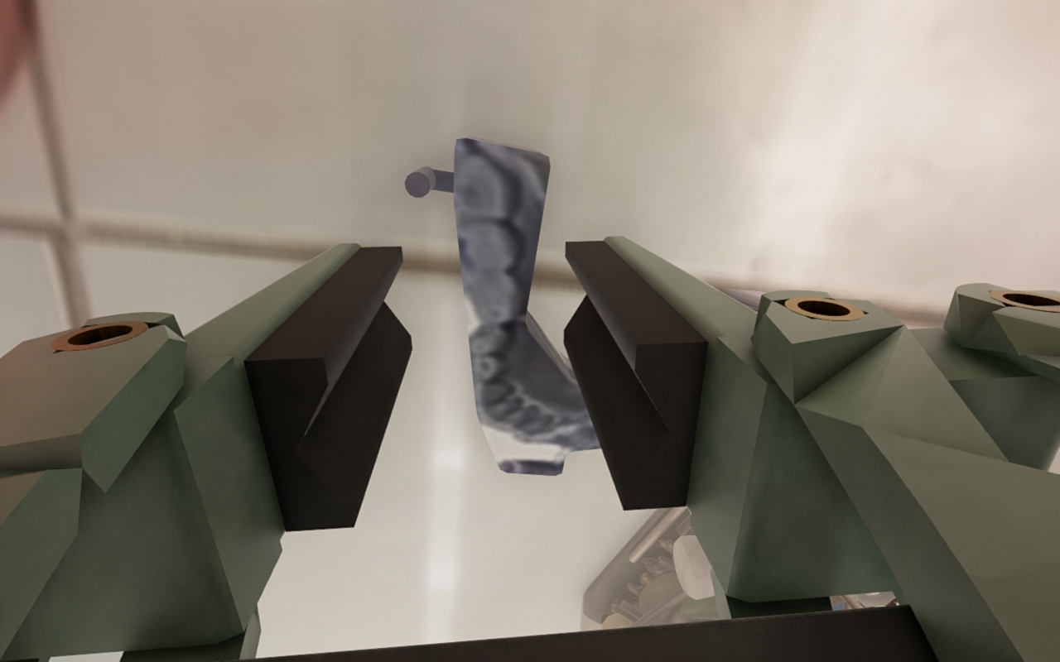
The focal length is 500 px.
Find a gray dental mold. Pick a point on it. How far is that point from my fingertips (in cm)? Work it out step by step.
Where the fingertips would meet: pixel (486, 297), depth ≈ 9.9 cm
Gray dental mold: pixel (537, 439), depth ≈ 11.2 cm
Forward = object depth - fingertip depth = 11.2 - 9.9 = 1.3 cm
Right of the fingertips ≈ 1.0 cm
Down from the fingertips ≈ 3.1 cm
Total distance = √(forward² + right² + down²) = √(1.3² + 1.0² + 3.1²) = 3.5 cm
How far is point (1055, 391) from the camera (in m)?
0.04
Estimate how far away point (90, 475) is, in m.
0.03
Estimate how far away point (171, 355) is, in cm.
3.9
